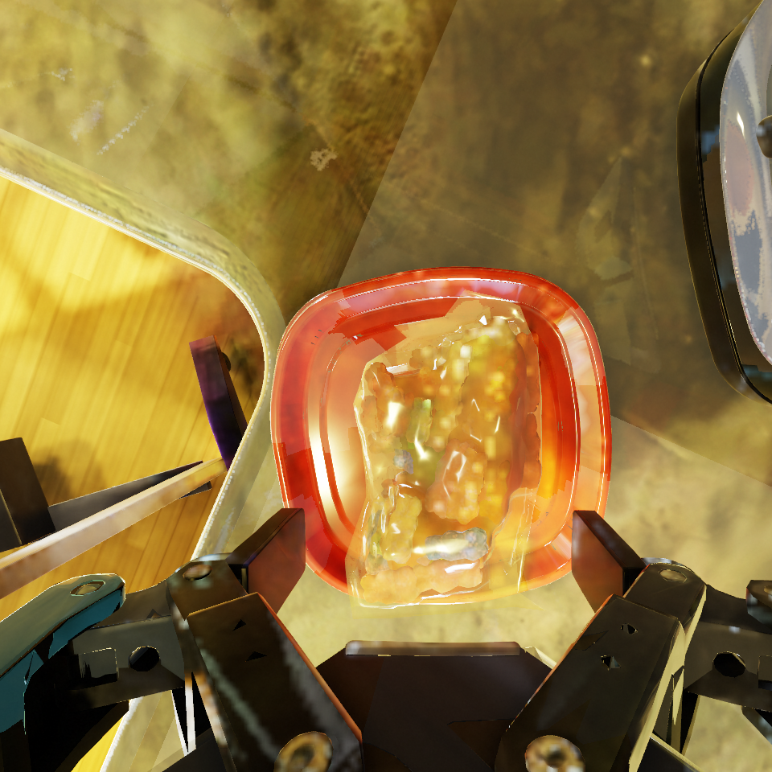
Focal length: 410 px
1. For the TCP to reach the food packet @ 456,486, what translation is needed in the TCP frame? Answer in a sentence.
For the jaws to reach the food packet @ 456,486, they need to travel 0.8 cm right, 0.4 cm up and 2.6 cm forward.
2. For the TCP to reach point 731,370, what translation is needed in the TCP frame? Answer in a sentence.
For the jaws to reach point 731,370, they need to travel 13.0 cm right, 5.2 cm up and 4.0 cm forward.
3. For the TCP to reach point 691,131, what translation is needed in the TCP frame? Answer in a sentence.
For the jaws to reach point 691,131, they need to travel 10.6 cm right, 15.2 cm up and 3.7 cm forward.
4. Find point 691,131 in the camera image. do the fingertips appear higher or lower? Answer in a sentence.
The fingertips are lower in the camera image.
